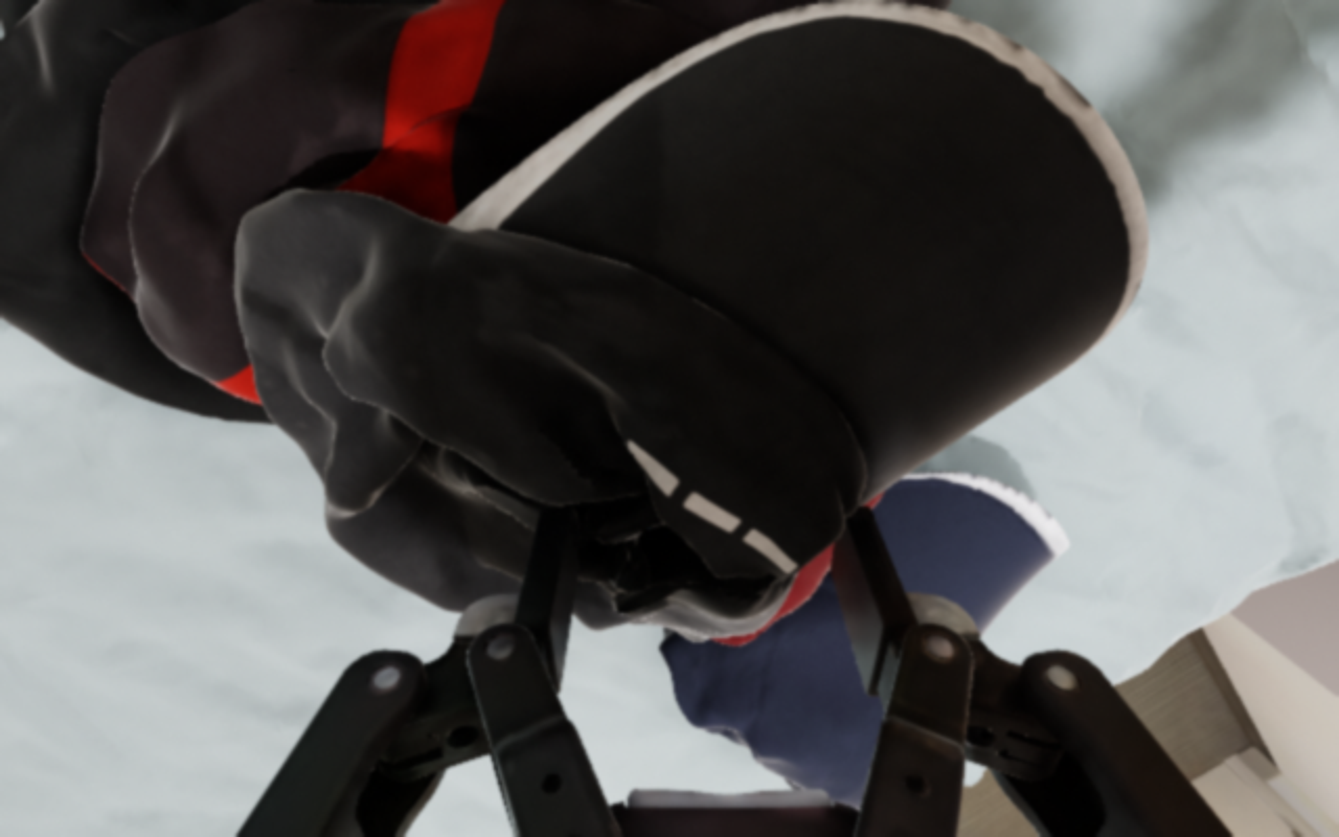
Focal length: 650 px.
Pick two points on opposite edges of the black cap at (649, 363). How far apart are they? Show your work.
Actual size ≈ 20.3 cm
Opposite edges: (322, 484), (1137, 185)
Apparent size = sqrt((1137 - 322)^2 + (484 - 185)^2) = 868 px
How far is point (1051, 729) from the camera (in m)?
0.105
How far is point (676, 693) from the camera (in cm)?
33.2
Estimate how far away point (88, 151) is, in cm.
19.5
